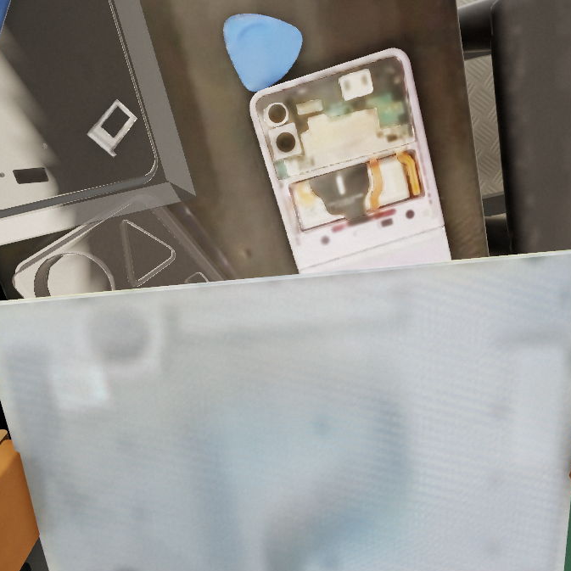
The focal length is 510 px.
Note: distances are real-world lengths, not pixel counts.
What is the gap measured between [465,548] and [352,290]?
1.56 inches

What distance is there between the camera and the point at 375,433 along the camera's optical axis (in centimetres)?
6.2

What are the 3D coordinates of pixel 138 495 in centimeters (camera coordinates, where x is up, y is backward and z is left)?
(-2.6, -6.3, 1.8)

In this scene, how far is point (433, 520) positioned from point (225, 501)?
27 mm

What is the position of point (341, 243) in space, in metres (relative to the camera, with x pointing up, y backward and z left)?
(0.020, -0.244, -0.027)

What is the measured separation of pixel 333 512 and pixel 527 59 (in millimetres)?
550

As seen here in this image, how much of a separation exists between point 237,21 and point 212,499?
0.691 ft

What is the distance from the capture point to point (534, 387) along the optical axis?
0.06 m

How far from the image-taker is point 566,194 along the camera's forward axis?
1.756 ft

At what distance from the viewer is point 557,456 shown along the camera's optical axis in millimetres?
64

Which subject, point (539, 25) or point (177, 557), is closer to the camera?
point (177, 557)

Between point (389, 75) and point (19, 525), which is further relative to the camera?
point (389, 75)

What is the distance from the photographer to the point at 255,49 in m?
0.22

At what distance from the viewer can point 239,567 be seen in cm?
6.7

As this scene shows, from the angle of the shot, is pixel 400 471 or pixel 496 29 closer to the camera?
pixel 400 471

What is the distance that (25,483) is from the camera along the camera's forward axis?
0.203 feet

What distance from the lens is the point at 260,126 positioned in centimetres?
22.8
